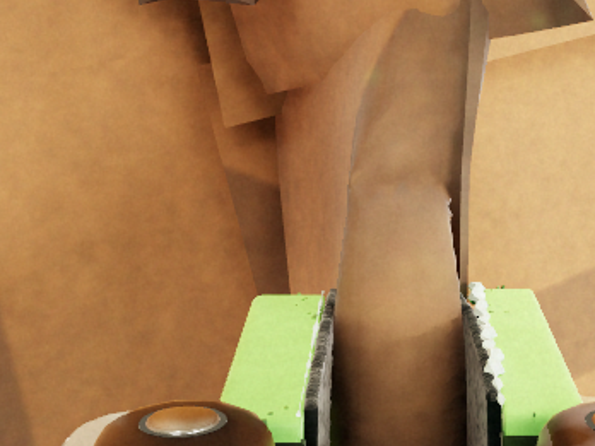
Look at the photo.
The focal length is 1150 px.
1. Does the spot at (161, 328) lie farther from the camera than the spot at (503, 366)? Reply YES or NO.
YES
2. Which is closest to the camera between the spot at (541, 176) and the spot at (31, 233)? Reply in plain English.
The spot at (31, 233) is in front.
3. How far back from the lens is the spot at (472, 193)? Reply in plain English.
Depth: 20.1 cm.
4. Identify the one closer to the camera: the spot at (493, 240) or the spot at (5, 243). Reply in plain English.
That's the spot at (5, 243).
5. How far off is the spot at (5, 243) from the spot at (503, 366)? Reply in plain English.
About 9.6 cm apart.
